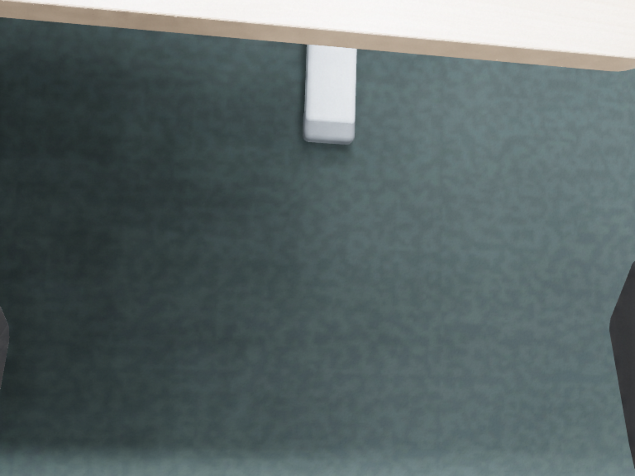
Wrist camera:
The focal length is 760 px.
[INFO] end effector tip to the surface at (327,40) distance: 0.193 m
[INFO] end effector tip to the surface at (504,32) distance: 0.208 m
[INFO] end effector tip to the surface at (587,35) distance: 0.226 m
